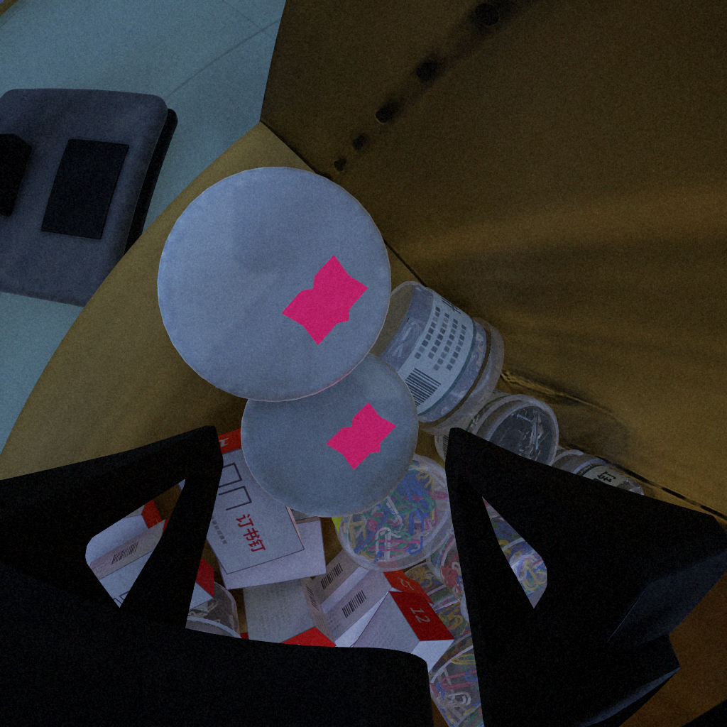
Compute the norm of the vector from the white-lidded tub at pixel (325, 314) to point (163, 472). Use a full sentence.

From the white-lidded tub at pixel (325, 314) to point (163, 472) it is 5.2 cm.

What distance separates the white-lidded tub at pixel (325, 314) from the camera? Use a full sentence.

The depth at the white-lidded tub at pixel (325, 314) is 8.9 cm.

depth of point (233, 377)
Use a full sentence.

From where the picture was taken, point (233, 377) is about 8.5 cm away.

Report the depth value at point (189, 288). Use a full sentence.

From where the picture was taken, point (189, 288) is about 7.8 cm away.

